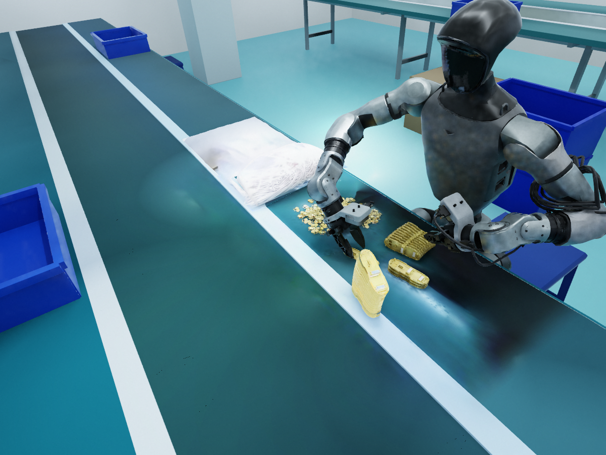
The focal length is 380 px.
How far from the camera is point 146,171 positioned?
1.330 metres

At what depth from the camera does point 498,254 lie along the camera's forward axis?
3.266 feet

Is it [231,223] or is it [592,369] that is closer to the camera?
[592,369]

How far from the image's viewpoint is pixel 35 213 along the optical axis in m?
1.099

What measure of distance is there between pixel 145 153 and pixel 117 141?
7.91 inches

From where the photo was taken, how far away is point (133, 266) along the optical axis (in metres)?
0.953

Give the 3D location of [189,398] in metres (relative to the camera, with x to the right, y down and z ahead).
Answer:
(-0.204, 0.307, 0.677)

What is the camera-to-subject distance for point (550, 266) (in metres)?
1.283

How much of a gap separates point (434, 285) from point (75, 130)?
63.61 inches

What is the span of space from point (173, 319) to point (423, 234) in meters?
0.621

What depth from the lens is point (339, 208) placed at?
0.883 meters

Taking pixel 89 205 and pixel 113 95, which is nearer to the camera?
pixel 89 205

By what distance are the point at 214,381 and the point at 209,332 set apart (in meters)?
0.112

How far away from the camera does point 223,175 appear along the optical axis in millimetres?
1265

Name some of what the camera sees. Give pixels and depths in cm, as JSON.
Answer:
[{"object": "yellow tray", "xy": [405, 248], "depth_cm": 91.8}]

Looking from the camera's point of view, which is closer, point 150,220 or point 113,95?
point 150,220

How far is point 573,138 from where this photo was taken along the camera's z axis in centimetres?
185.0

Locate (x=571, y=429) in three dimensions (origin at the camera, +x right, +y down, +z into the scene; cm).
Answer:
(42.8, 32.1, 60.1)
